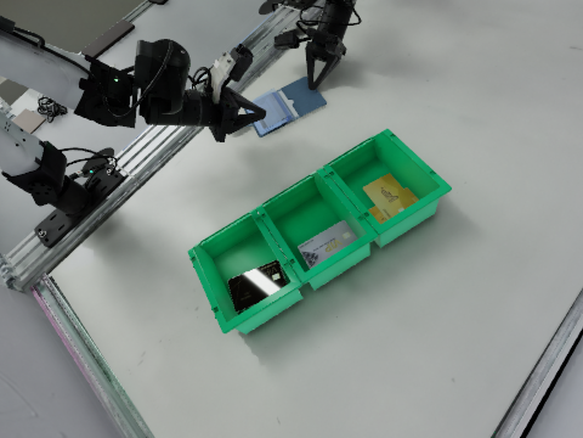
### How far do you reckon point <54, 275> is from the blue card holder at <286, 108>, in m?
0.561 m

### Which is closer to the camera if you compare the blue card holder at <286, 108> and the green bin at <215, 267>?
the green bin

### What is the distance between the camera and point <98, 231>, in m?
0.671 m

### From the camera's point of view, is point <492, 17> more than 1 m away?
no

### what's the real distance the green bin at <215, 267> to point <330, 237>
Answer in m.
0.202 m

